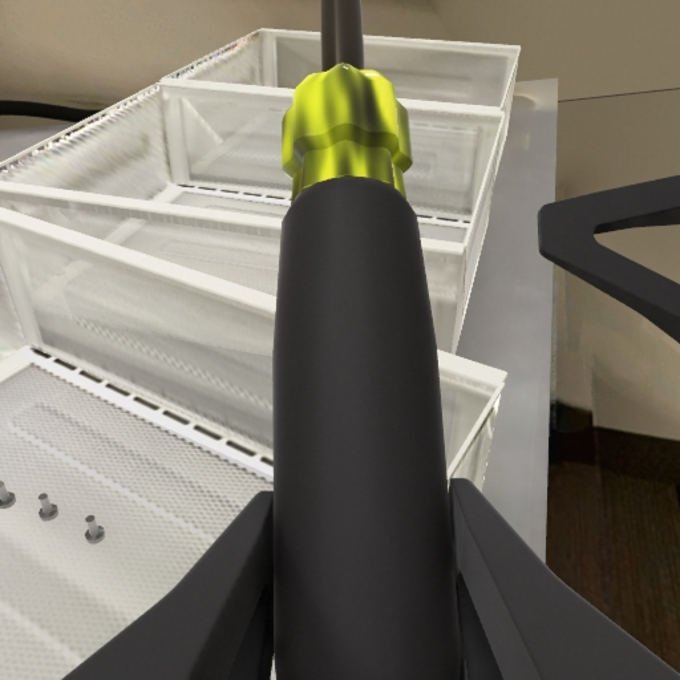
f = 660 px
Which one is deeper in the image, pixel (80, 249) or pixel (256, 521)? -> pixel (80, 249)
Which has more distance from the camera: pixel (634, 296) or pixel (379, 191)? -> pixel (634, 296)
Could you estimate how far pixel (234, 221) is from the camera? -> 0.383 m
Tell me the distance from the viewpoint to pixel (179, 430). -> 0.383 m
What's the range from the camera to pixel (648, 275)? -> 0.178 m
